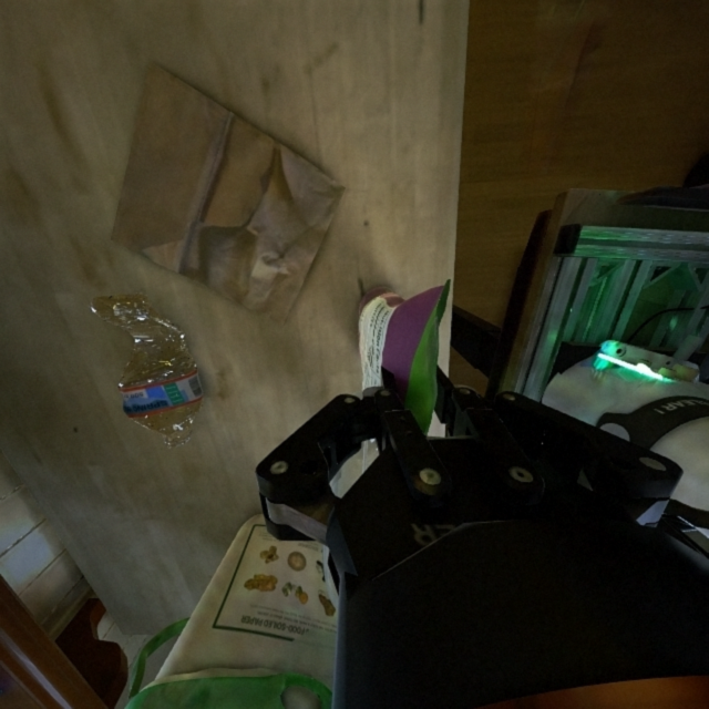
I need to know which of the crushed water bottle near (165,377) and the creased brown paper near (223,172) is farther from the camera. crushed water bottle
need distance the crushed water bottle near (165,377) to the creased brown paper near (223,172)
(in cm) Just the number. 22.6
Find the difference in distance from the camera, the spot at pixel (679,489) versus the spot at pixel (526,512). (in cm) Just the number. 18.3
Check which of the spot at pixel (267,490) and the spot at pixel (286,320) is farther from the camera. spot at pixel (286,320)
